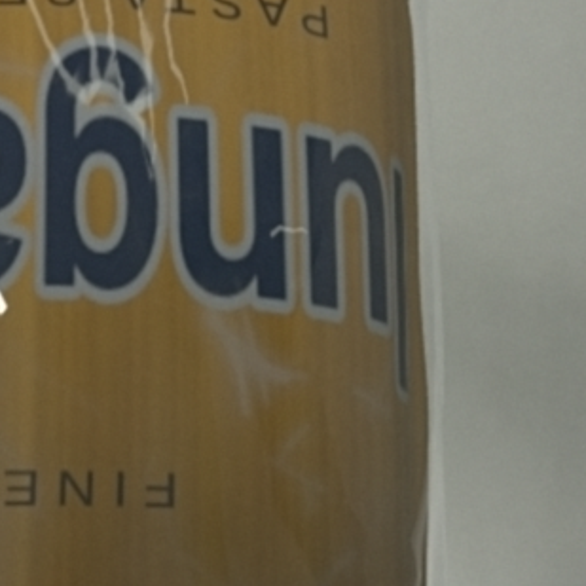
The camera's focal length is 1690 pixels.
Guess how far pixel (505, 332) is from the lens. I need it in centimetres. 40.7 cm
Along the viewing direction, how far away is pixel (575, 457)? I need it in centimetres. 39.8 cm
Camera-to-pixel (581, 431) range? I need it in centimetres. 40.0 cm
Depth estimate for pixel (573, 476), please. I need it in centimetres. 39.7 cm
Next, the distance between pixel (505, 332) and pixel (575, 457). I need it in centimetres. 3.4 cm
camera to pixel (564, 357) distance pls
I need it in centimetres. 40.6 cm
